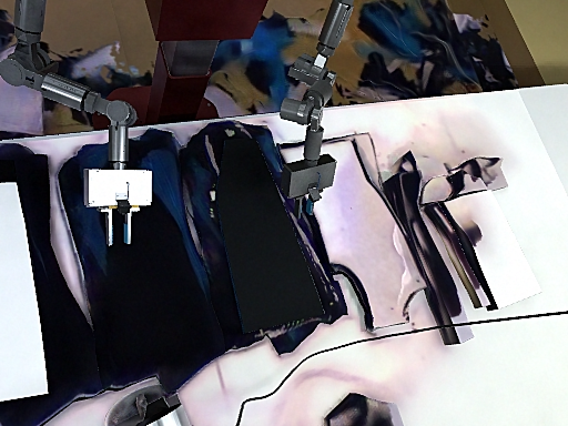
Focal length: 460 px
A string stretched from the pale pink cloth at pixel <371, 163> to the dark strip at pixel <407, 209> would measure 0.21 m.
Between the spot at pixel <67, 295> and the dark strip at pixel <407, 209>, the more distant from the lens is the dark strip at pixel <407, 209>.
The estimated depth of the pale pink cloth at pixel <371, 163> from the camera is 1.60 m.
The depth at the spot at pixel <201, 220> is 1.31 m.
The spot at pixel <181, 80> lies at roughly 1.38 m from the camera.
The image puts the spot at pixel <392, 195> at a depth of 1.57 m.
Of the spot at pixel <204, 34> and the spot at pixel <88, 186>, the shallower in depth is the spot at pixel <88, 186>.
